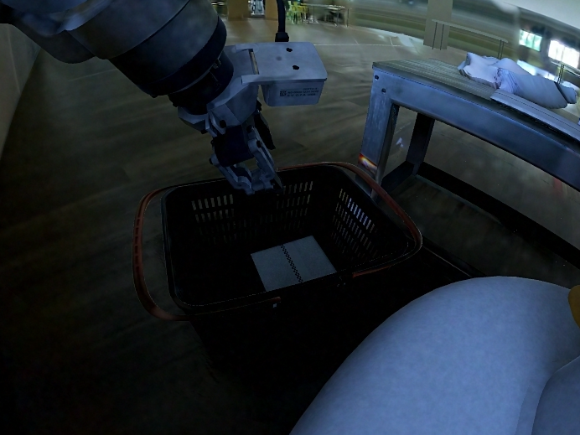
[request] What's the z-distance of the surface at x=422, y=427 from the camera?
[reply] 5.9 inches
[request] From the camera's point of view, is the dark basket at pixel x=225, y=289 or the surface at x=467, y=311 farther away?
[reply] the dark basket at pixel x=225, y=289
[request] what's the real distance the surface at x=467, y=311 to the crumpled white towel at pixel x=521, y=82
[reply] 20.8 inches
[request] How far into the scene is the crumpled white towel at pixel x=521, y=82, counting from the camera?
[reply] 17.7 inches
